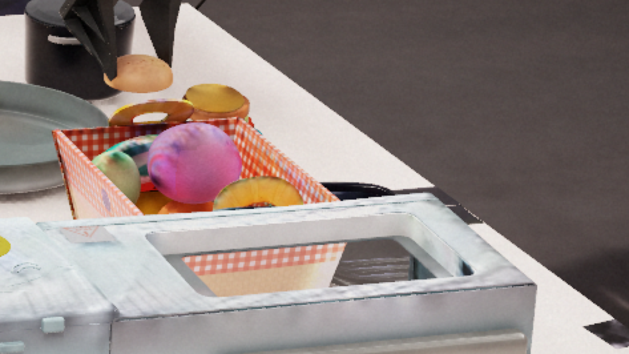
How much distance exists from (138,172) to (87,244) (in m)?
0.498

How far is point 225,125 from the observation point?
268.4 centimetres

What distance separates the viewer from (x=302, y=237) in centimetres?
216.8

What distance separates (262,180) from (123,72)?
437 mm

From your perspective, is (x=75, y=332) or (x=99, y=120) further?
(x=99, y=120)

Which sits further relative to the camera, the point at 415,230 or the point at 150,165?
the point at 150,165

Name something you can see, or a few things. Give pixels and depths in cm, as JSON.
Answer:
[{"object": "purple toy", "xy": [190, 160], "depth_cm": 255.5}, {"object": "toy burger top bun", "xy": [134, 75], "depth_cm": 283.5}]

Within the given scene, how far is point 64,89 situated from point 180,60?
0.202m

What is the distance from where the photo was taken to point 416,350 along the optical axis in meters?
2.050

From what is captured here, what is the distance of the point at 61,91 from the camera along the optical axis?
2986 mm

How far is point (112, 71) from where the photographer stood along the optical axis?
2.838 meters

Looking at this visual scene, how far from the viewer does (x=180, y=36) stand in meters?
3.230

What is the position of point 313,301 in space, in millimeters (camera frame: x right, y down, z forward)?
(-1, 85, 2020)

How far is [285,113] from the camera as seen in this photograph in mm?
3012

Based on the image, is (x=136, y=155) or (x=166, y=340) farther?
(x=136, y=155)

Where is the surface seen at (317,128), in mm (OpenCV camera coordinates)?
(3, -49, 2977)

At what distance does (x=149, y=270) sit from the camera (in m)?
2.049

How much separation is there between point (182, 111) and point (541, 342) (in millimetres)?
398
